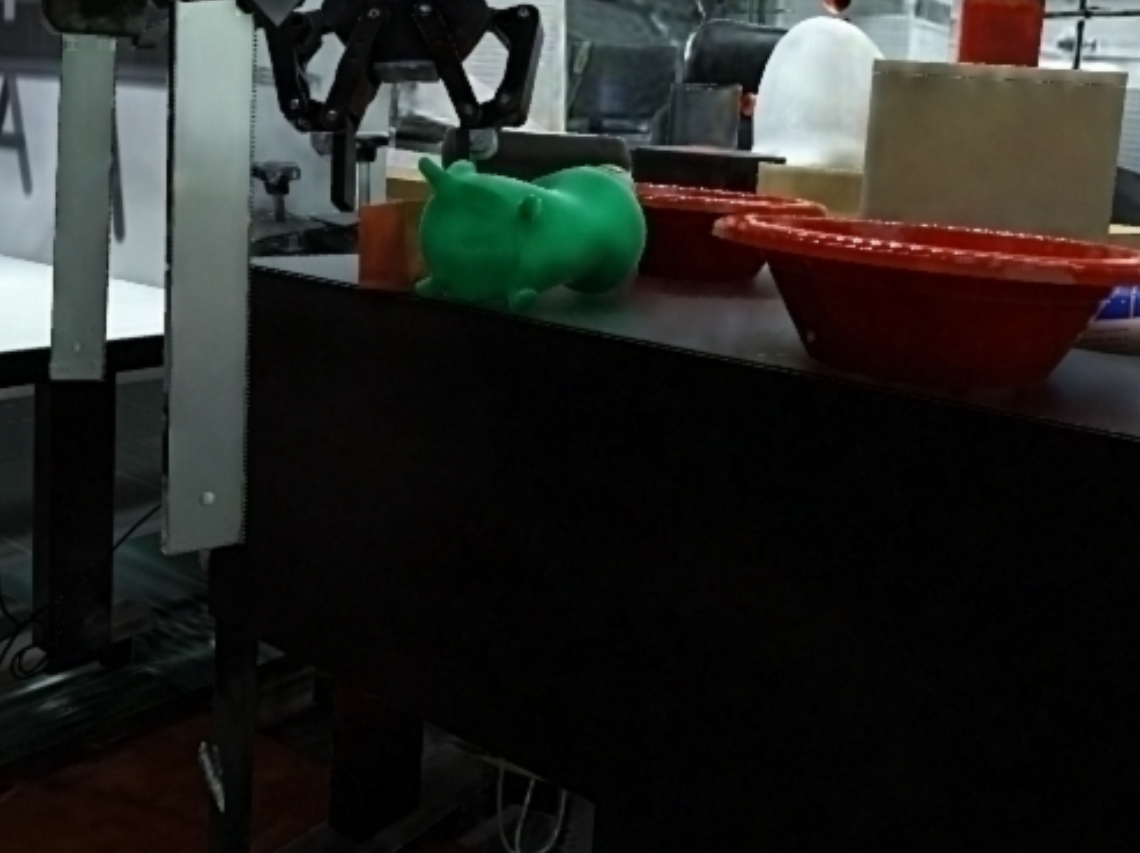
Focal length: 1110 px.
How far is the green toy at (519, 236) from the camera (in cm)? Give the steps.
True span ≈ 10.8 cm
Edges: (418, 232), (644, 241)
Apparent span = √((644 − 418)² + (241 − 232)²) = 226 px
Depth = focal length × true span ÷ apparent span = 1110 × 10.8 ÷ 226 = 53.0 cm
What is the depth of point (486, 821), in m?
1.333
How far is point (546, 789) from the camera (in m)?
1.353
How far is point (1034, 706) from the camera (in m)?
0.364
